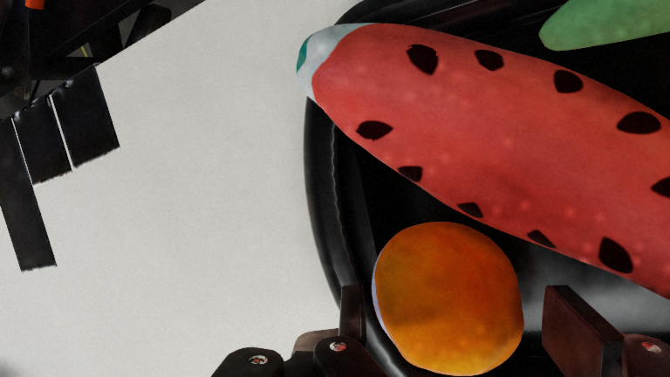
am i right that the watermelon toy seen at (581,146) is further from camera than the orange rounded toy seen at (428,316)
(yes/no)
no

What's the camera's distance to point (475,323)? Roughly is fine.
6 inches

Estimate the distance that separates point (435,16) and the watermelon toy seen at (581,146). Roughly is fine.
2 inches

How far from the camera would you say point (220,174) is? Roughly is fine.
10 inches

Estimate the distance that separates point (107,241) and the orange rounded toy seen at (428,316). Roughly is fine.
9 inches

